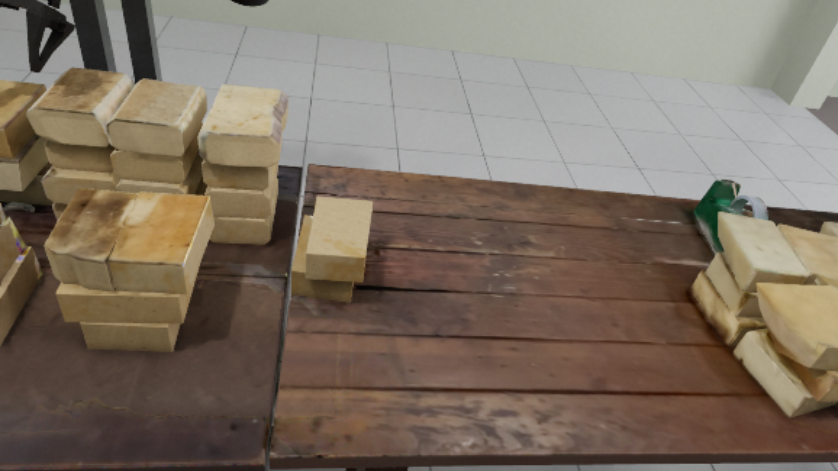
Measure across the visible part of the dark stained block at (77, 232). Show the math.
Physical size ≈ 7.3 cm
Opposite edges: (54, 227), (115, 242)
Apparent size = sqrt((115 - 54)^2 + (242 - 227)^2) = 63 px
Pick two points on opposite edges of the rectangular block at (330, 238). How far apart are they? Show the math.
Physical size ≈ 8.0 cm
Opposite edges: (308, 236), (366, 243)
Apparent size = sqrt((366 - 308)^2 + (243 - 236)^2) = 58 px
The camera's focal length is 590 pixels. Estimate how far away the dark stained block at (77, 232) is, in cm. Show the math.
Depth = focal length * physical size / apparent size = 590 * 7.3 / 63 = 68.4 cm
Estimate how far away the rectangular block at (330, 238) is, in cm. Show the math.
Depth = focal length * physical size / apparent size = 590 * 8.0 / 58 = 81.4 cm
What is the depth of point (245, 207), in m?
0.898
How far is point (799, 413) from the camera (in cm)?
86.6
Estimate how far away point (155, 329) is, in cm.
73.0
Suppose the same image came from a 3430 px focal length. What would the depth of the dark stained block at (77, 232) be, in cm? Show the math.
Depth = focal length * physical size / apparent size = 3430 * 7.3 / 63 = 397.4 cm
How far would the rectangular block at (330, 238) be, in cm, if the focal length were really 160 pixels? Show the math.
Depth = focal length * physical size / apparent size = 160 * 8.0 / 58 = 22.1 cm
